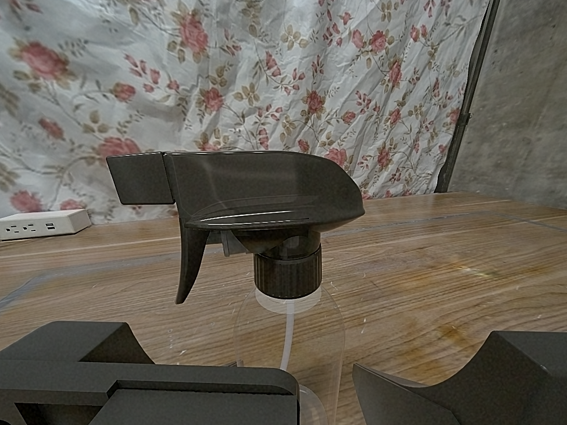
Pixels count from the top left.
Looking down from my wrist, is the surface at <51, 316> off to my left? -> Yep
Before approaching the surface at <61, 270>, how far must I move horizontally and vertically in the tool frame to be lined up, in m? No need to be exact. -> 0.40 m to the left, 0.04 m down
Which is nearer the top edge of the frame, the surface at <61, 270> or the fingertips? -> The surface at <61, 270>
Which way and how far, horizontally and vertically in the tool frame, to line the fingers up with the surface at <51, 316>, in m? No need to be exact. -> 0.30 m to the left, 0.04 m down
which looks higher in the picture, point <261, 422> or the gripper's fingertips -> The gripper's fingertips
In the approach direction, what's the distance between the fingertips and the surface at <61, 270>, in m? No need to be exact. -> 0.20 m
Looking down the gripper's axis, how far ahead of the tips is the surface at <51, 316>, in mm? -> 95 mm
